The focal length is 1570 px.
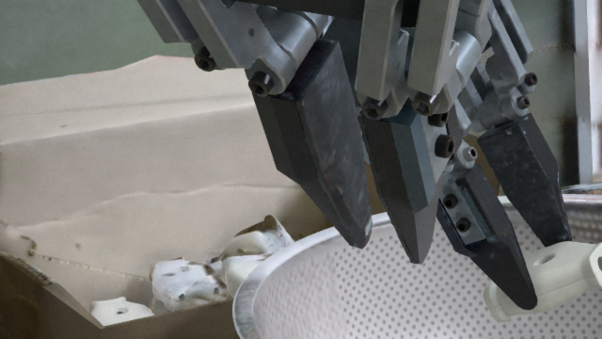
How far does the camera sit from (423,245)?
37.8cm

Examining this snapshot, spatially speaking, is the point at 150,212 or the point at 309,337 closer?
the point at 309,337

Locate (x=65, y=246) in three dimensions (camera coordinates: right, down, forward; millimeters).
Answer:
(-129, 42, 858)

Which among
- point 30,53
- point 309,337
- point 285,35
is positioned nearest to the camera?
point 285,35

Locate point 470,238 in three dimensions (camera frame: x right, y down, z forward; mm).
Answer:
(62, 25, 574)

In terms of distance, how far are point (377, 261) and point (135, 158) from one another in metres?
0.186

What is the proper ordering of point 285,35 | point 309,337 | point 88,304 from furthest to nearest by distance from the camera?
point 88,304, point 309,337, point 285,35

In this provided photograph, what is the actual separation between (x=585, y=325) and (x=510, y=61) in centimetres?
21.8

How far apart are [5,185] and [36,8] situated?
425 millimetres

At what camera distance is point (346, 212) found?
378 millimetres

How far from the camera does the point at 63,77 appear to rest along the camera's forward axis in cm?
94.0

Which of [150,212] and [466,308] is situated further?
[150,212]

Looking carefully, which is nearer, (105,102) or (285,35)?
(285,35)

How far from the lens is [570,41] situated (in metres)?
2.098

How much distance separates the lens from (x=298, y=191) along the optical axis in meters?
0.930

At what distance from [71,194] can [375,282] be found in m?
0.198

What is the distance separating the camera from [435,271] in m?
0.761

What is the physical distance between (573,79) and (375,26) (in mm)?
1859

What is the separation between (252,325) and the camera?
0.608 metres

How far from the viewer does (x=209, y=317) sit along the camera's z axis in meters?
0.726

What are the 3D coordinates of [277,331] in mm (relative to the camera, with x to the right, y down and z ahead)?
(-10, 71, 685)

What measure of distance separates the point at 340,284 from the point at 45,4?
1.922 ft

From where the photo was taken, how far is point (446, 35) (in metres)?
0.294
